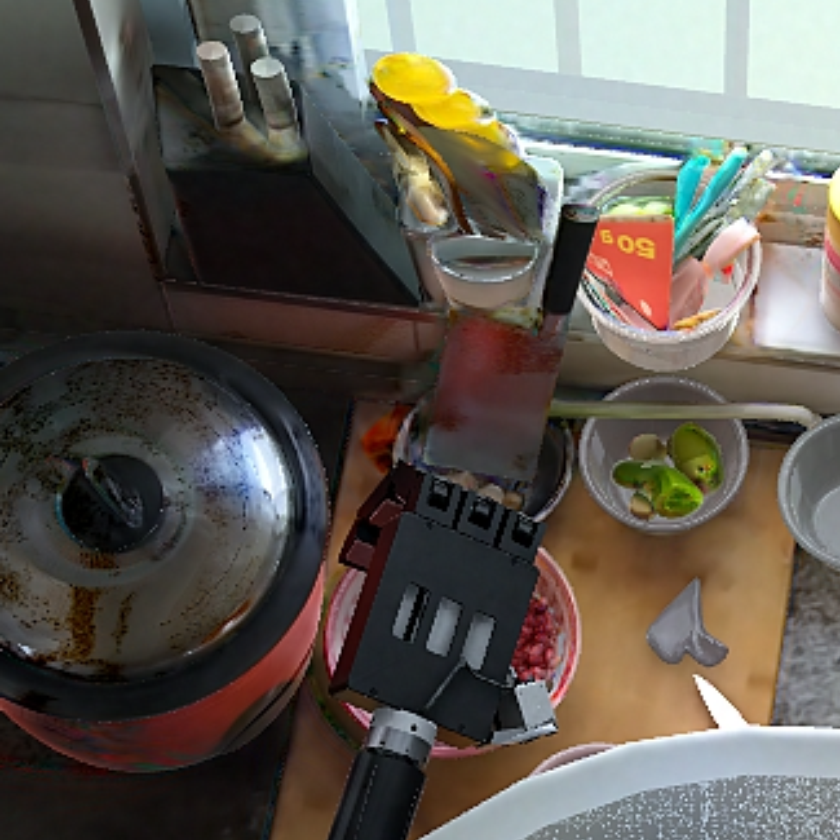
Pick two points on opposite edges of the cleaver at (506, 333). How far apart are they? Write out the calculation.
True size ≈ 8.5 cm
Edges: (447, 319), (563, 348)
Size in pixels = sqrt((563 - 447)^2 + (348 - 319)^2) = 120 px
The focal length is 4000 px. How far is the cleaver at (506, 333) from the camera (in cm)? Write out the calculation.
Distance = focal length * true size / size in pixels = 4000 * 8.5 / 120 = 283.3 cm
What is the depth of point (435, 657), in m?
2.705
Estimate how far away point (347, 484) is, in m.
2.959
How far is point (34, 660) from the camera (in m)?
2.681
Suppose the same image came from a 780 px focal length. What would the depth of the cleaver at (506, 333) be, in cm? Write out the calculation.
Distance = focal length * true size / size in pixels = 780 * 8.5 / 120 = 55.2 cm
